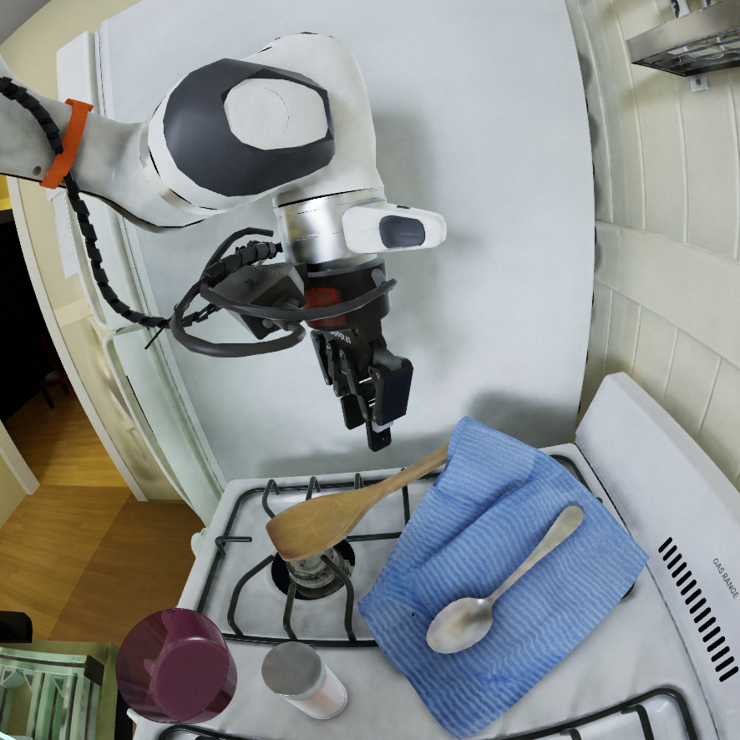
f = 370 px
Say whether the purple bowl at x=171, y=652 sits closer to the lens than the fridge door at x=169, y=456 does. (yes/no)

yes

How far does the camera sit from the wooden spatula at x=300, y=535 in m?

0.36 meters

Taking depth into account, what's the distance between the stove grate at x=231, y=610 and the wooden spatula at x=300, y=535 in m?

0.11 meters

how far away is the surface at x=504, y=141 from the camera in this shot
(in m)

0.37 meters

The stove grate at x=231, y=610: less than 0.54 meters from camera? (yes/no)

yes

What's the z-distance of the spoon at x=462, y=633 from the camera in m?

0.24 meters

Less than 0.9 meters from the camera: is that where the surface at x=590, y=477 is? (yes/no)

yes

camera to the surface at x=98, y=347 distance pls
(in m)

1.37 meters

